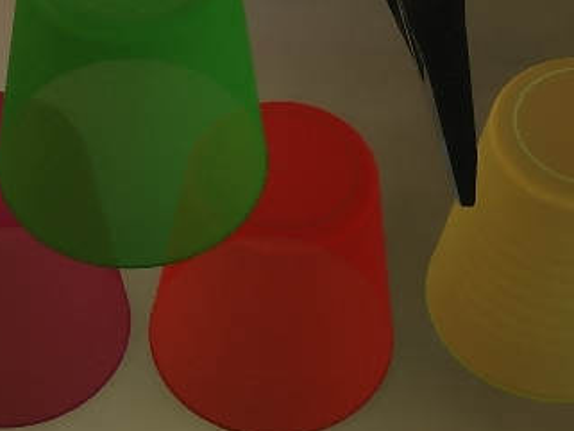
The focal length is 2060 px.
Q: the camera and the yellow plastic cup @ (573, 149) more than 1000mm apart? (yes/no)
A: No
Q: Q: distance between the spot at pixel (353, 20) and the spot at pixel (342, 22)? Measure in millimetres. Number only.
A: 4
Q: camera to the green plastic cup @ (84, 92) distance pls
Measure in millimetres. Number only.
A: 511
